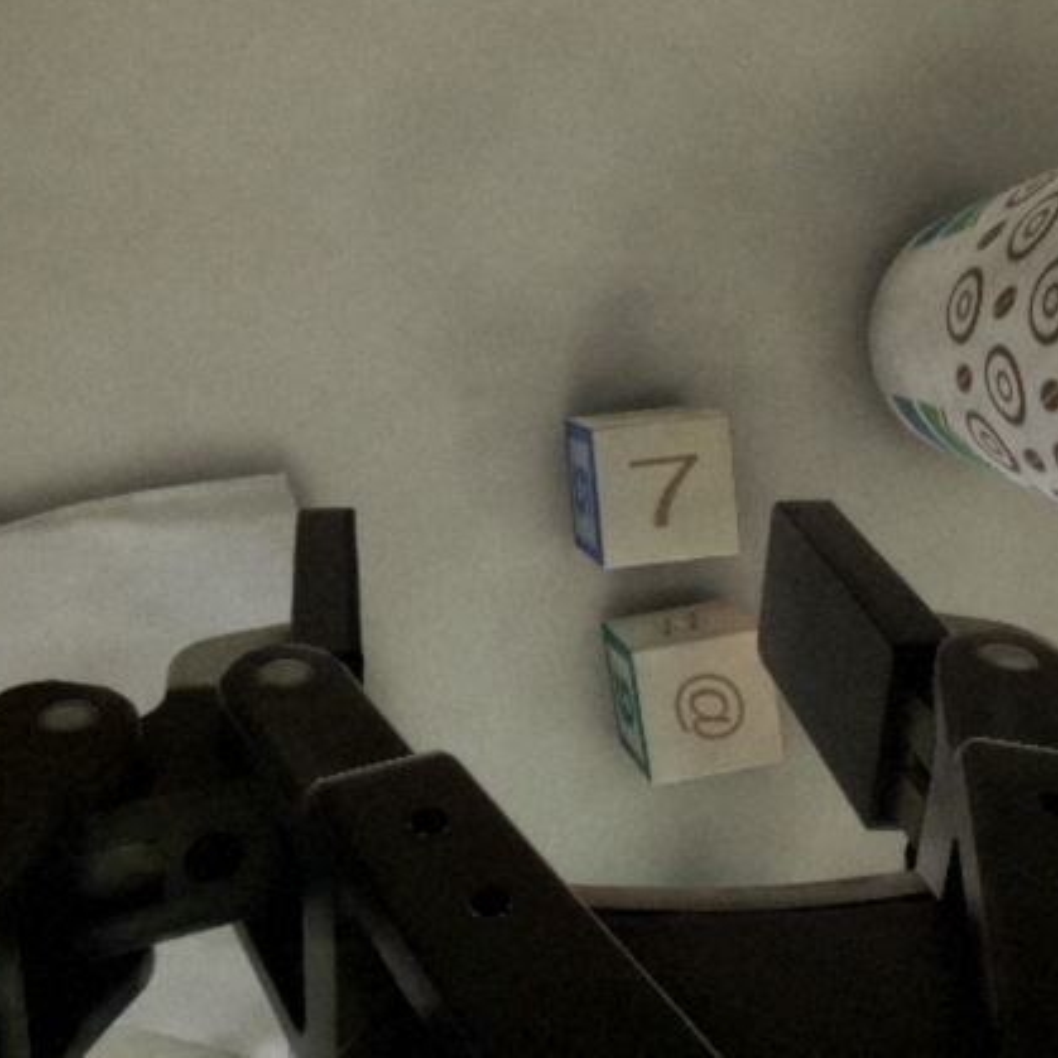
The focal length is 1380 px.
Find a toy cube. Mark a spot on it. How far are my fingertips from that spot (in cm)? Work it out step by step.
Where the fingertips would meet: pixel (554, 569), depth ≈ 17.3 cm
Toy cube: pixel (637, 503), depth ≈ 29.2 cm
Forward = object depth − fingertip depth = 29.2 − 17.3 = 11.9 cm
Right of the fingertips ≈ 3.3 cm
Down from the fingertips ≈ -0.4 cm
Total distance = √(forward² + right² + down²) = √(11.9² + 3.3² + (-0.4)²) = 12.4 cm
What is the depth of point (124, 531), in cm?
31.3
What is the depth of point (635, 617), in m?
0.323
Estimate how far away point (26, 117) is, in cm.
30.8
